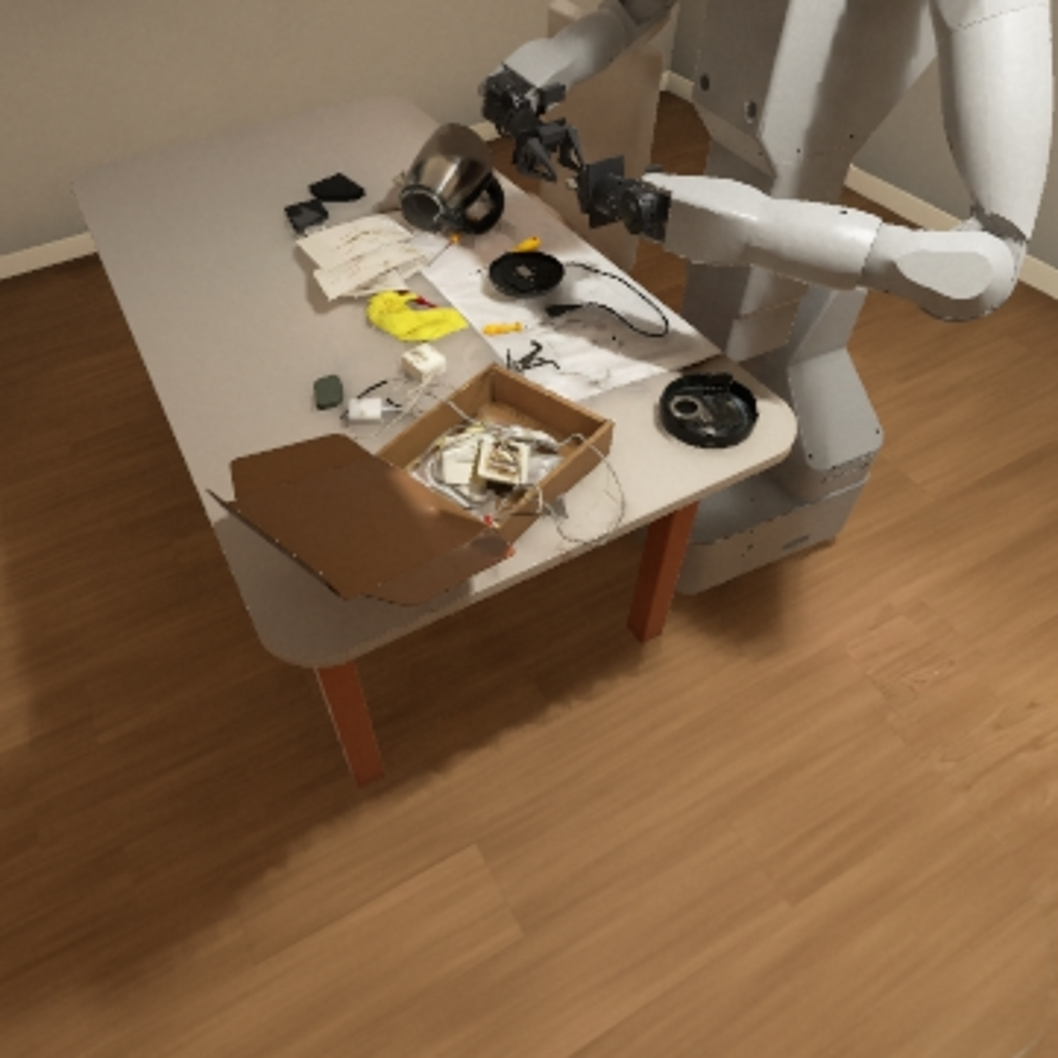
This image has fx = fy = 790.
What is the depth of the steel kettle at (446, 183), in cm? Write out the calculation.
Physical size ~ 21.9 cm
Edges: (431, 136), (463, 234)
Size in pixels = sqrt((463 - 431)**2 + (234 - 136)**2) = 103 px
Depth = focal length * physical size / size in pixels = 790 * 21.9 / 103 = 168.0 cm
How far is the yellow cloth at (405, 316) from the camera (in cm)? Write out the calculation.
Physical size ~ 16.0 cm
Edges: (372, 304), (450, 333)
Size in pixels = sqrt((450 - 372)**2 + (333 - 304)**2) = 83 px
Depth = focal length * physical size / size in pixels = 790 * 16.0 / 83 = 152.3 cm
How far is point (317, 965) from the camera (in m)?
1.43
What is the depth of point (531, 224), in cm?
168.2
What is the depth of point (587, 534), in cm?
112.1
